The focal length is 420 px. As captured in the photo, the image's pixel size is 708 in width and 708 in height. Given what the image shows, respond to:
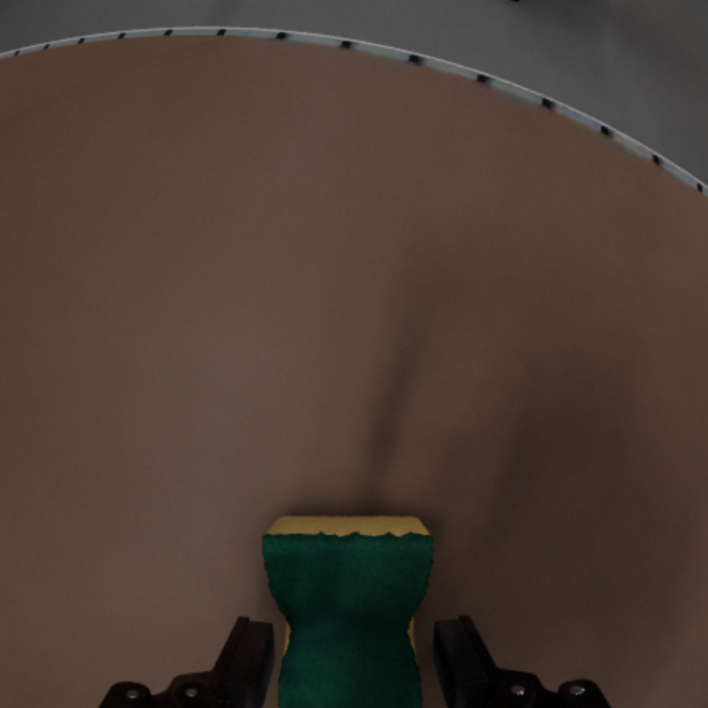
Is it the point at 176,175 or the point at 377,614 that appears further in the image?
the point at 176,175

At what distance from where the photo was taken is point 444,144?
0.634 ft

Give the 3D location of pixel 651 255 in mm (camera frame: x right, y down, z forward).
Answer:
(164, -58, 190)

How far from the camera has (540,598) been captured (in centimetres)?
17.6

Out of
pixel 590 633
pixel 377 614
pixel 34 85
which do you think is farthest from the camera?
pixel 34 85

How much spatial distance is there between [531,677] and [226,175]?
24.7cm

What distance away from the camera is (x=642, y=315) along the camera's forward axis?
18.8 centimetres

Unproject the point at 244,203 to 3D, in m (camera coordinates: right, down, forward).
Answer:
(-0.052, -0.073, 0.190)

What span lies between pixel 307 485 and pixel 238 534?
41 millimetres

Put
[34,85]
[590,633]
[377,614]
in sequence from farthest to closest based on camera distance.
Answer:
[34,85] > [590,633] > [377,614]

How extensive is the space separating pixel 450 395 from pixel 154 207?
0.563 ft

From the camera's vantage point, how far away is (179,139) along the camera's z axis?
19.3cm

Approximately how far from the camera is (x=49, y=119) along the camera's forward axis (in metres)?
0.196

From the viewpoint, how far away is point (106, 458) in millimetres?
180

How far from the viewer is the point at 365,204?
0.624ft

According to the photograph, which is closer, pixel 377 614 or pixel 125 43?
pixel 377 614

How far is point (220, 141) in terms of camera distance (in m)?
0.193

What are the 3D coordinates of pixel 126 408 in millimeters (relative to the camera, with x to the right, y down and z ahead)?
(-110, 24, 182)

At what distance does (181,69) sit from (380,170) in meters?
0.140

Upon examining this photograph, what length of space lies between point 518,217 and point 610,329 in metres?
0.073

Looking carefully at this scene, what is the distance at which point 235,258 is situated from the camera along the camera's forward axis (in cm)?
18.8

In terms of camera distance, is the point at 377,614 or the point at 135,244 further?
the point at 135,244

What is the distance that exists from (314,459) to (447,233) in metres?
0.120
